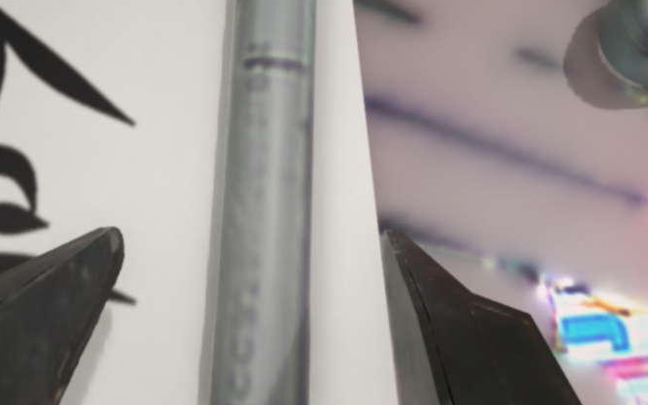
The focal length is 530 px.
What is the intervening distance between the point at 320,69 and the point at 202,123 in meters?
0.034

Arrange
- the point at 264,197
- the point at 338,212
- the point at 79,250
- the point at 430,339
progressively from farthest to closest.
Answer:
the point at 338,212 → the point at 264,197 → the point at 79,250 → the point at 430,339

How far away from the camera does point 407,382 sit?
0.066 m

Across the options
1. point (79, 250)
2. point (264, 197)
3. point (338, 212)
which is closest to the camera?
point (79, 250)

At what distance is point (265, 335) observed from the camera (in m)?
0.108

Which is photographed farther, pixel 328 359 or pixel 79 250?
pixel 328 359

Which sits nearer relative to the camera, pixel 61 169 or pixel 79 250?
pixel 79 250

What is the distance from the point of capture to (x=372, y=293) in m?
0.131

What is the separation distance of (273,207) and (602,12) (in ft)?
0.352

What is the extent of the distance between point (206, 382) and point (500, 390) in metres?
0.095

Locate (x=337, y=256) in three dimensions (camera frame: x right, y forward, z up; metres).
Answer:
(0.003, 0.133, -0.013)

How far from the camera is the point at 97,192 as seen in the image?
0.136m

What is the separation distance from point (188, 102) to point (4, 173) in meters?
0.050

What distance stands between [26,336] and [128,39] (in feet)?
0.333

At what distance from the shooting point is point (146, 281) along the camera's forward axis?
132 millimetres

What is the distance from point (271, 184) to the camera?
0.115m

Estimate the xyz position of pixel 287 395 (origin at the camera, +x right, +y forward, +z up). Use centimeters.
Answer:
(-0.7, 10.8, -3.9)

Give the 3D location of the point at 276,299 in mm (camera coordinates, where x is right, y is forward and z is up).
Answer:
(-10, 111, -20)

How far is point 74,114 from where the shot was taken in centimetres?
14.0

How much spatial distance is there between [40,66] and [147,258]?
6.1 cm

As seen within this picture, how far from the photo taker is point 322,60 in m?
0.142

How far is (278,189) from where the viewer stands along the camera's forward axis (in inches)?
4.54
